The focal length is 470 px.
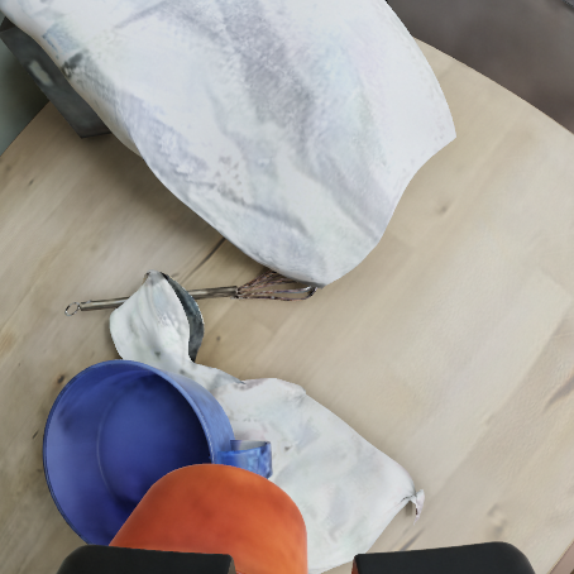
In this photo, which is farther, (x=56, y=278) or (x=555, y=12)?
(x=555, y=12)

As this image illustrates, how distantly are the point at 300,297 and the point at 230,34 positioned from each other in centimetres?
15.9

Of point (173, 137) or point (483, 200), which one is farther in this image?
point (483, 200)

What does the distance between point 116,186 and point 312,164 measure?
0.167 m

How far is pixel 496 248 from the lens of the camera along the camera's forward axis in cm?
28.2

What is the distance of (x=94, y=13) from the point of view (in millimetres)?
212

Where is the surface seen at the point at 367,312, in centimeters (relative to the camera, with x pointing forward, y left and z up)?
(28.0, -4.8, -1.5)

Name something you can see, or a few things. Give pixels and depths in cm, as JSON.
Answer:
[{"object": "white crumpled sheet", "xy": [207, 77], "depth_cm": 23.6}]

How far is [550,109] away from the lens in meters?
0.530

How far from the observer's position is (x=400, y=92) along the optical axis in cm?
24.3

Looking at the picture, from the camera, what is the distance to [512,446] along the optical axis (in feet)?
0.802

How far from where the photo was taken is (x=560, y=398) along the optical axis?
24.8cm

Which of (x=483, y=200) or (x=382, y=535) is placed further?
(x=483, y=200)

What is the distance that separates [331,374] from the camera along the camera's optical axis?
0.892 ft

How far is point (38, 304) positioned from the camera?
12.36 inches

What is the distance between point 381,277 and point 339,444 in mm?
104

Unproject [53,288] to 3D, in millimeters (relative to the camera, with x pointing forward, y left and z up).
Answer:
(316, 169, 2)

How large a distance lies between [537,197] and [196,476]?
277 millimetres
